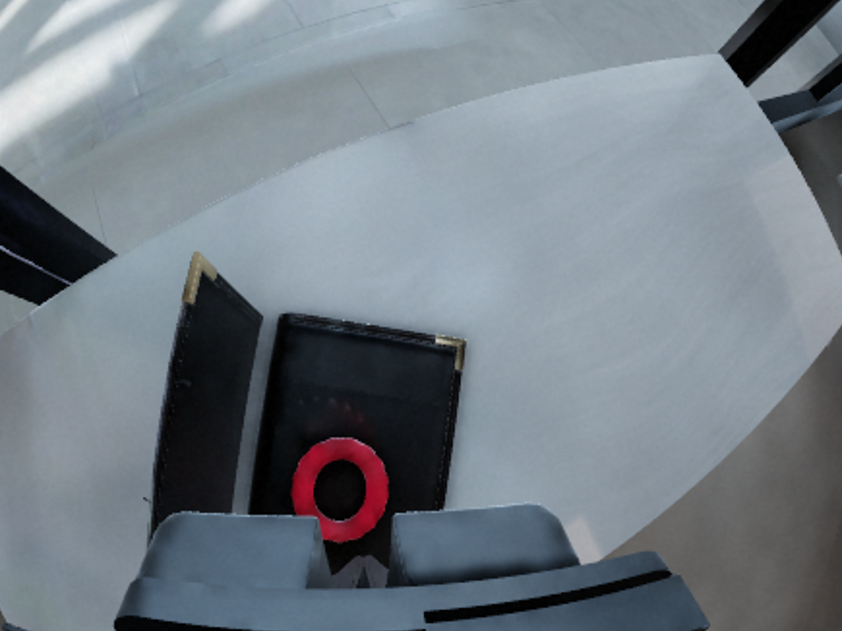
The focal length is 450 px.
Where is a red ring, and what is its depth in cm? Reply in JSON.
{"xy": [370, 475], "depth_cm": 32.7}
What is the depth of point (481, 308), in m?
0.37
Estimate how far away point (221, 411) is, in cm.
27.4
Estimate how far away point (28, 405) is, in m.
0.34
